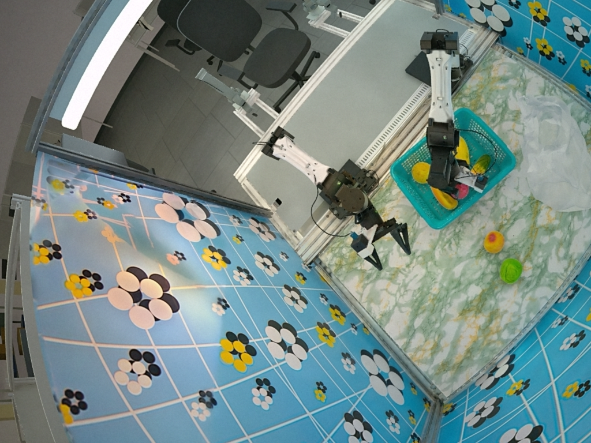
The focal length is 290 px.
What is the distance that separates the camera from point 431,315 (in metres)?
0.857

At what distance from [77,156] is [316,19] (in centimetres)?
130.5

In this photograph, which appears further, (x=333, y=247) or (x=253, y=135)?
(x=253, y=135)

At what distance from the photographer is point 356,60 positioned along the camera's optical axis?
3.757 ft

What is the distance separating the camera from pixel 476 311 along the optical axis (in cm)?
78.2

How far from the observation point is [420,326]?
2.858 ft

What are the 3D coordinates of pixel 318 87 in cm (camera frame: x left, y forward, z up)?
(-10.5, 122.8, 60.0)

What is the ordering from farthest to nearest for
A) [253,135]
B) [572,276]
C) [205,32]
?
[253,135] → [205,32] → [572,276]

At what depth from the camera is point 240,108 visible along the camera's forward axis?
143.6 centimetres

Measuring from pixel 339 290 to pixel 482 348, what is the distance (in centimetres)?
56.7

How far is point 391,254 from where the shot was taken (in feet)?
3.169

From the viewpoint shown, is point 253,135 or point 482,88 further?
point 253,135

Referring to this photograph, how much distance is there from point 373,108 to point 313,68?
1429 mm

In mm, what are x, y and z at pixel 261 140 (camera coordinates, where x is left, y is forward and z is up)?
(164, 1364, 387)

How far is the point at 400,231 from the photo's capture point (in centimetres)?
68.2

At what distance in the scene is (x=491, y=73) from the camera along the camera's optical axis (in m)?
0.834

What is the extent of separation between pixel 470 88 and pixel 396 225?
67.2cm
